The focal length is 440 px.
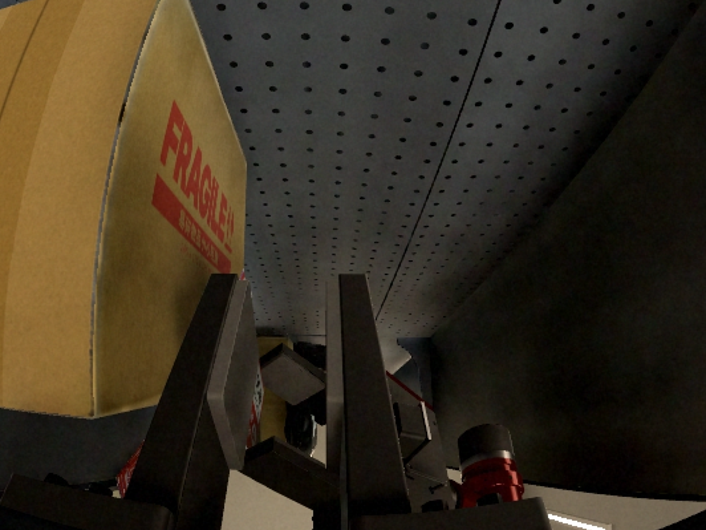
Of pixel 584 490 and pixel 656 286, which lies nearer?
pixel 656 286

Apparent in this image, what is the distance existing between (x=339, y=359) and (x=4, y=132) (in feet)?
0.487

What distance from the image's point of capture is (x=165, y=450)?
0.201 ft

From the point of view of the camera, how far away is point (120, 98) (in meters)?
0.123

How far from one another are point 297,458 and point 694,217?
0.927 feet

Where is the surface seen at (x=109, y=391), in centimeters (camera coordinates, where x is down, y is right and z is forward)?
(3.9, -7.3, 11.7)

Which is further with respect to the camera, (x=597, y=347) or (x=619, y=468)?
(x=597, y=347)

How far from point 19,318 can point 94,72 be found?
0.290ft

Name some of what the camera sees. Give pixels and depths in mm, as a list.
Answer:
- brown cardboard box [53,272]: 113 mm

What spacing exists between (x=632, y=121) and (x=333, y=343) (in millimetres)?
331

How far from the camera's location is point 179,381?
0.074 meters

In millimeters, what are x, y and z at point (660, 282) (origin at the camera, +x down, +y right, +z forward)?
(15, 225, 272)

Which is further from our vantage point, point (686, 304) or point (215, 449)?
point (686, 304)

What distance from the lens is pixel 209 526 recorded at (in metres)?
0.068

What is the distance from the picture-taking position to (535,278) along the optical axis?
0.485 metres

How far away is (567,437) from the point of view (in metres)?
0.391

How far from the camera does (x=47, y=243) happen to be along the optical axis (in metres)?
0.114

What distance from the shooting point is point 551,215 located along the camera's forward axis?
1.455 feet
